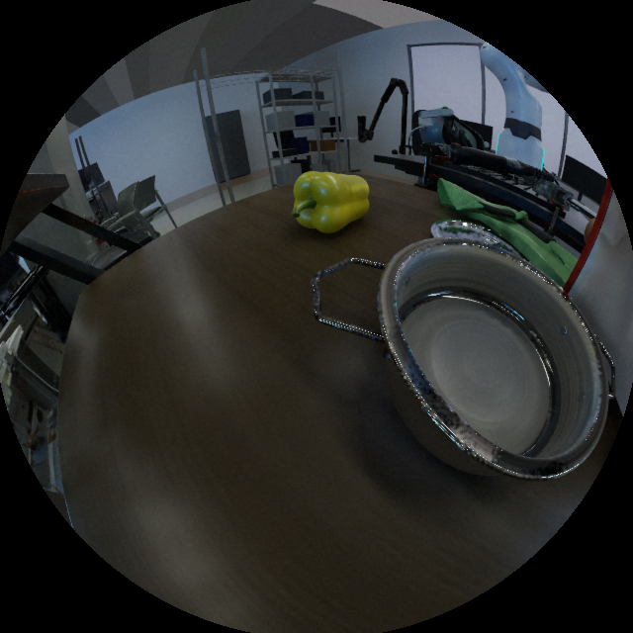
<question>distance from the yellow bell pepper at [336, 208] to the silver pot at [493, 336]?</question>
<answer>around 11.9 cm</answer>
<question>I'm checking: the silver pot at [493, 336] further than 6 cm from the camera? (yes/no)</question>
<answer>yes</answer>
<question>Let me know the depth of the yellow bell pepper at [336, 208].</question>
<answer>around 13.4 cm</answer>
